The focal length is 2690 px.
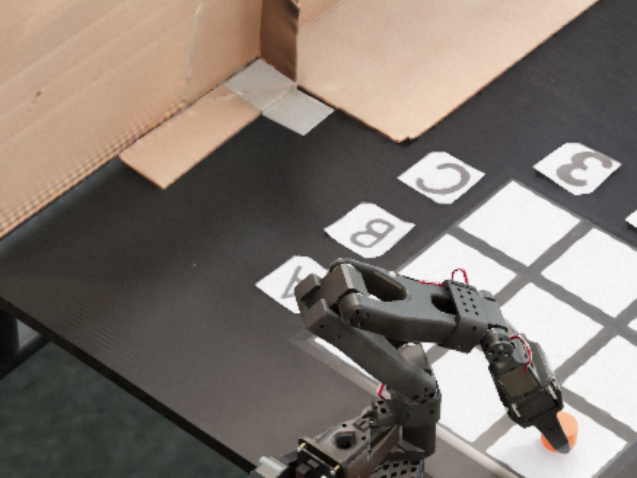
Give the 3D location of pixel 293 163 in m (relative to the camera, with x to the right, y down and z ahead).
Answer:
(-0.024, -0.072, 2.595)

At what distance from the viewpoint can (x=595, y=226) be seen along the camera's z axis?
2.529 meters

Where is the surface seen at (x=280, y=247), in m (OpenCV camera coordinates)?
(-0.035, 0.007, 2.511)

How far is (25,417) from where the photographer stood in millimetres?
3348

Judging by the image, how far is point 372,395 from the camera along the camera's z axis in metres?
2.373

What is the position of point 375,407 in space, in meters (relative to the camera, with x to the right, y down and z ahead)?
(0.047, 0.140, 2.252)

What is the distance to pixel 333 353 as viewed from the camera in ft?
7.907

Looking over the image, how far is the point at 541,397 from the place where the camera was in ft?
7.354

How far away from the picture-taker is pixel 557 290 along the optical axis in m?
2.466

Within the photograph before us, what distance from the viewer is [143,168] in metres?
2.581

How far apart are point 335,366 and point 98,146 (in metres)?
0.340

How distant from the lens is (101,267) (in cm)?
249.2

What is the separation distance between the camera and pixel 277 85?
2.668 metres
